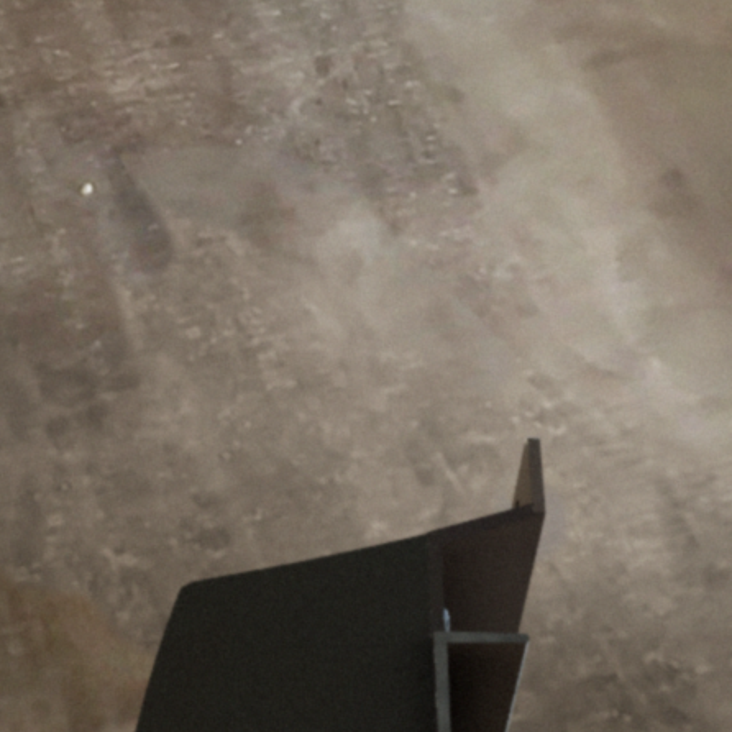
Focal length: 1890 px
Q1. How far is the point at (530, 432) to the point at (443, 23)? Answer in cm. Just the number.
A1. 11.8

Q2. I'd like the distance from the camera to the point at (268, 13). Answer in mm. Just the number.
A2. 447

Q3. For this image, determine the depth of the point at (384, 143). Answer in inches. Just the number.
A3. 16.6

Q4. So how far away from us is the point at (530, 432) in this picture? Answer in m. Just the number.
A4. 0.375

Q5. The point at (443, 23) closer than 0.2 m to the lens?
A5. no

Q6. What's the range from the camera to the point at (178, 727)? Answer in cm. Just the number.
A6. 21.4

